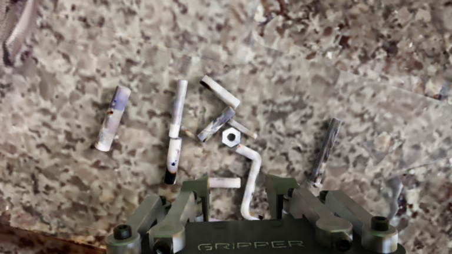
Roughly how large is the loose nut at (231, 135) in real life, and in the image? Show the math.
Actual size ≈ 1.4 cm
Endpoints: (231, 127), (231, 147)
Size in the image = 147 − 127 = 20 px
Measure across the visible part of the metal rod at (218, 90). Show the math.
Actual size ≈ 3.0 cm
Endpoints: (201, 78), (237, 105)
Size in the image = √((237 − 201)² + (105 − 78)²) = 45 px
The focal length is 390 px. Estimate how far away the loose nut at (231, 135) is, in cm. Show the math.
Depth = focal length × actual size ÷ size in the image = 390 × 1.4 ÷ 20 = 27.3 cm
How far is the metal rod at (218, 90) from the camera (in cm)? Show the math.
Depth = focal length × actual size ÷ size in the image = 390 × 3.0 ÷ 45 = 26.0 cm
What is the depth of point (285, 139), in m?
0.275
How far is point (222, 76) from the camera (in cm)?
26.7
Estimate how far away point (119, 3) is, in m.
0.258
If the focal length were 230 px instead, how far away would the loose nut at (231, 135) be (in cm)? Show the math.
Depth = focal length × actual size ÷ size in the image = 230 × 1.4 ÷ 20 = 16.1 cm
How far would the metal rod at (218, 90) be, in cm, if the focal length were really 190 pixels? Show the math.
Depth = focal length × actual size ÷ size in the image = 190 × 3.0 ÷ 45 = 12.7 cm
